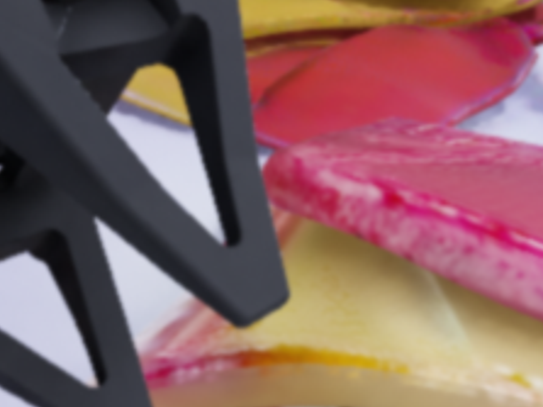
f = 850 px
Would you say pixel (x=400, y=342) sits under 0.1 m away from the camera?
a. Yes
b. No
b.
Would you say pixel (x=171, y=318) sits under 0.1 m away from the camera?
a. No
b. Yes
a.
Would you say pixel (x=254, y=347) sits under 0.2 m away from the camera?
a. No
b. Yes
a.
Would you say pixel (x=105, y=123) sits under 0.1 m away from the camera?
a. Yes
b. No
b.
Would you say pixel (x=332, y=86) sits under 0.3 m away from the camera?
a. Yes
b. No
b.
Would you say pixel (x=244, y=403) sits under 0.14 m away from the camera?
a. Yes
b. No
b.
